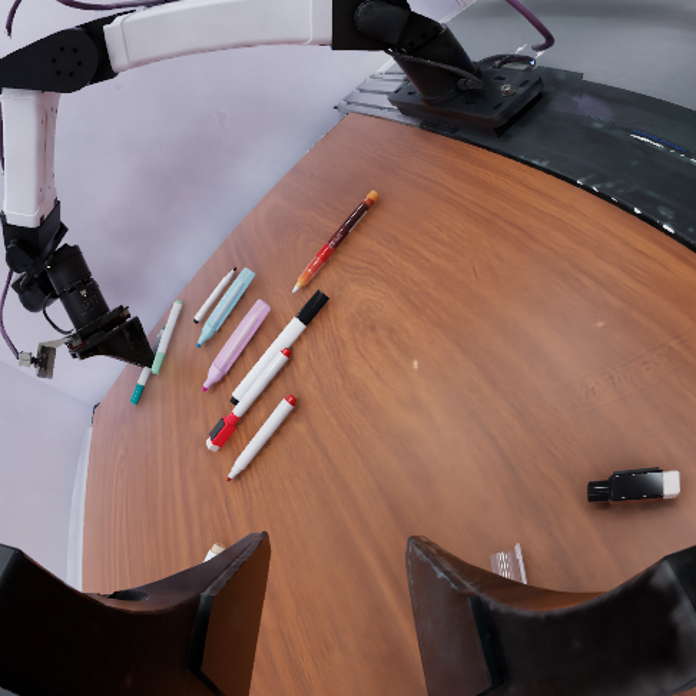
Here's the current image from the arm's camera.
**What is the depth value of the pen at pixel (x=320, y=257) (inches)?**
Approximately 14.3 in.

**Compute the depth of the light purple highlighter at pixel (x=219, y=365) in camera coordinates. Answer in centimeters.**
Approximately 37.9 cm.

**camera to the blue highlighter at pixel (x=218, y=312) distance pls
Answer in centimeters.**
Approximately 44.0 cm.

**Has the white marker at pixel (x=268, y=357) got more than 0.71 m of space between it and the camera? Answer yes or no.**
No.

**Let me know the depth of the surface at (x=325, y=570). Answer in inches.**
Approximately 8.3 in.

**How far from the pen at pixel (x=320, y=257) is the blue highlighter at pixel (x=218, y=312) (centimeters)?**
Approximately 14.9 cm.

